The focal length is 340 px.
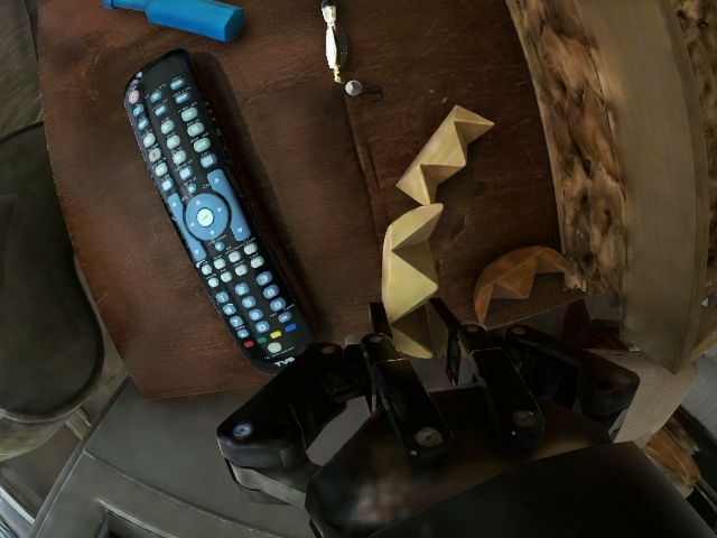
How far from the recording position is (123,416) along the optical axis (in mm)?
219

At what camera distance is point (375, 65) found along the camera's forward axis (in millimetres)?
172

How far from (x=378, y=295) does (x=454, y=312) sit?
2.16 inches

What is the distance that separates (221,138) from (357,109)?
0.259ft

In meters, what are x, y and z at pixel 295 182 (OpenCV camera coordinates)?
(-0.037, -0.051, 0.190)

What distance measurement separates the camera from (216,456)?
0.785 ft

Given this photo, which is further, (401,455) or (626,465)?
(401,455)

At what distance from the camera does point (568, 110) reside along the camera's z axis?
5.76 inches

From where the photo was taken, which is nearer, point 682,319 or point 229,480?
point 682,319

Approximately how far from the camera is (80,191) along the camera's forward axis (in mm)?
178

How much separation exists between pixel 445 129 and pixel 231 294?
0.15m

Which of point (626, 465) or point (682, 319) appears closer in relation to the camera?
point (626, 465)

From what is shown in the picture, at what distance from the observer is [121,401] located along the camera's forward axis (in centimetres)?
22.9

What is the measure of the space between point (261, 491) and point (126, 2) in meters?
0.27

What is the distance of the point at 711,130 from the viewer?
0.15 meters

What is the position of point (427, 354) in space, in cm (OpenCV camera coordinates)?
(3.4, 4.2, 15.8)

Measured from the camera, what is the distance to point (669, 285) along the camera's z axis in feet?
0.35

